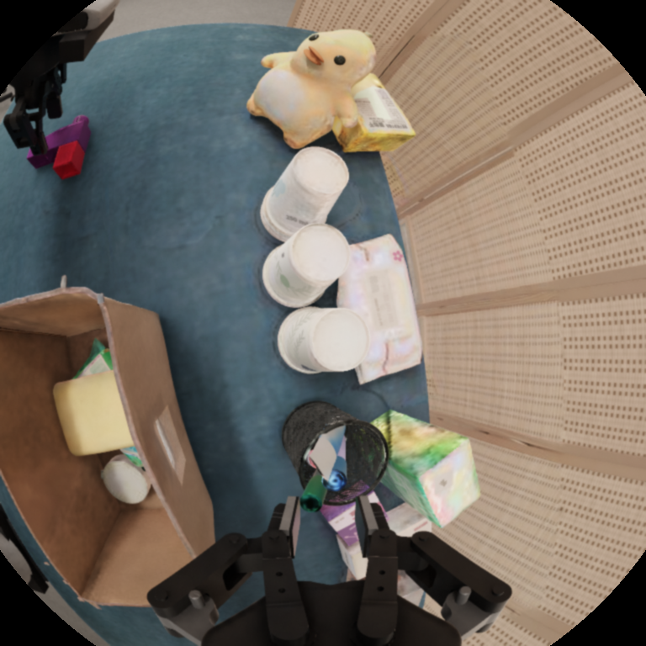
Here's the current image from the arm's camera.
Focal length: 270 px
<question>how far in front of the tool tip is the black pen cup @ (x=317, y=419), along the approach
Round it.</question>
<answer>10 cm.</answer>
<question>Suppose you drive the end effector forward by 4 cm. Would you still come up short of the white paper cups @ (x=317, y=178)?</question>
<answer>Yes.</answer>
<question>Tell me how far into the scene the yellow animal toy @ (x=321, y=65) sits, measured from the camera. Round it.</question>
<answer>21 cm.</answer>
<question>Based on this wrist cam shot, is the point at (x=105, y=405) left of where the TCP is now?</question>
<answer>Yes.</answer>
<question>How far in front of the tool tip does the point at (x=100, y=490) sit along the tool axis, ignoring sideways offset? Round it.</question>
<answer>5 cm.</answer>
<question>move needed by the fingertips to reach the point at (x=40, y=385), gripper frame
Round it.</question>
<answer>26 cm to the left, 6 cm up and 1 cm forward.</answer>
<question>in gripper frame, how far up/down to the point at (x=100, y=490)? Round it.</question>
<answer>7 cm down.</answer>
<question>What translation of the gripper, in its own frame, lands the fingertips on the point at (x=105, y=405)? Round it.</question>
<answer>20 cm to the left, 4 cm up and 4 cm forward.</answer>
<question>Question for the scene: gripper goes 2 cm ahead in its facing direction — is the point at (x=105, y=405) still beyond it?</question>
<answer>Yes.</answer>
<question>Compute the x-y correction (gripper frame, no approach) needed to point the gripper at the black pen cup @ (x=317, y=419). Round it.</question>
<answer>1 cm to the left and 3 cm up.</answer>
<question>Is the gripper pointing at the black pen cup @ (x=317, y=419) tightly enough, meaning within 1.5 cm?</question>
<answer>No.</answer>
